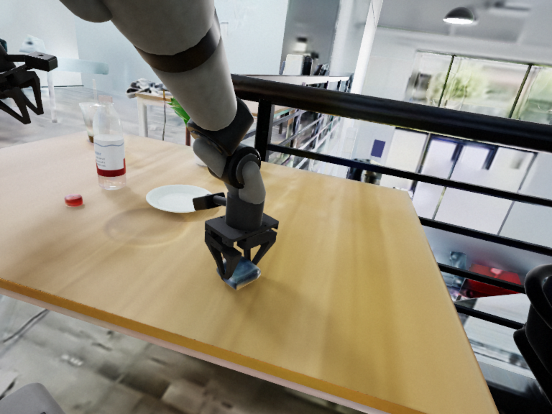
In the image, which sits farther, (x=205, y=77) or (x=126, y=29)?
(x=205, y=77)

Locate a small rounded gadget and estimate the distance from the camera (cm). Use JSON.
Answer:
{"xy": [246, 276], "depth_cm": 49.5}

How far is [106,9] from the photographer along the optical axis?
0.548ft

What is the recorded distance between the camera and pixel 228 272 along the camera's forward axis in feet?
1.56

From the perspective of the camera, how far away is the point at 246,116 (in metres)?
0.36

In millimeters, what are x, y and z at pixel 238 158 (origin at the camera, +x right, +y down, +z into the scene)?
(-47, -61, 389)

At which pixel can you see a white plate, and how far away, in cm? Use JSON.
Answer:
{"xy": [177, 200], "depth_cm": 73.9}

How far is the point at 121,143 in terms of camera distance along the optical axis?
71.5 cm

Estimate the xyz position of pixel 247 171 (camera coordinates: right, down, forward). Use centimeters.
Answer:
(-3.6, -4.5, 39.1)

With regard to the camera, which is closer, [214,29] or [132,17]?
[132,17]

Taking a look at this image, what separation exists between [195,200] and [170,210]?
0.566 feet

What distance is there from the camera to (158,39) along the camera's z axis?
18.8 cm

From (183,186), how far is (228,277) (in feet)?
1.27

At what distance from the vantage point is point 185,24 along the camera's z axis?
0.602 feet

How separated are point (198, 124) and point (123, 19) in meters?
0.16

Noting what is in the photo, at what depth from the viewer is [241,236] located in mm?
439

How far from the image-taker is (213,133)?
347mm

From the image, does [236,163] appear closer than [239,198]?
Yes

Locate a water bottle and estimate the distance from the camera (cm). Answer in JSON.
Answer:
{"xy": [108, 144], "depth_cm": 69.4}

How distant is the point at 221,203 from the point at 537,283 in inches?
30.46
